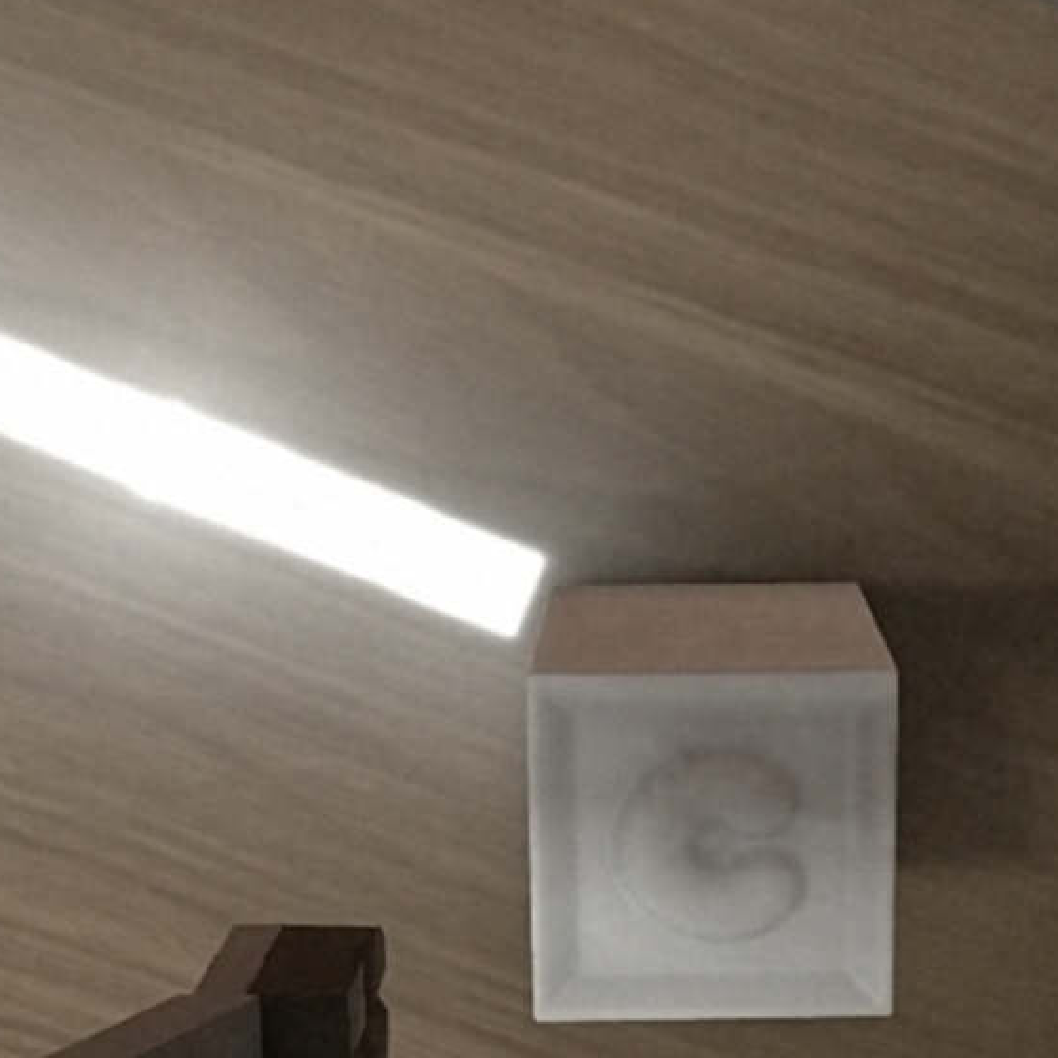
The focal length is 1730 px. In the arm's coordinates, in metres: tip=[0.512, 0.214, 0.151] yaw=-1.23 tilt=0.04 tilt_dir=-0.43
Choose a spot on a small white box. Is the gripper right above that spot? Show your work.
Small white box: at (680, 897)
Spot straight below the gripper: (742, 783)
Offset right in the image ≈ -0.008 m
Offset up in the image ≈ -0.016 m
Image right, in the arm's axes = (cos(yaw), sin(yaw)) = (cos(-1.23), sin(-1.23)) = (0.334, -0.942)
Image up, in the arm's axes = (-sin(yaw), cos(yaw)) = (0.942, 0.334)
Move = offset right × image right + offset up × image up = -0.008 × (0.334, -0.942) + (-0.016) × (0.942, 0.334) = (-0.018, 0.002) m
Goal = tip + move = (0.512, 0.214) + (-0.018, 0.002) = (0.494, 0.216) m
Length of the move = √((-0.018)² + 0.002²) = 0.018 m
Lined up (within 0.02 m)? 0.018 < 0.02, so yes
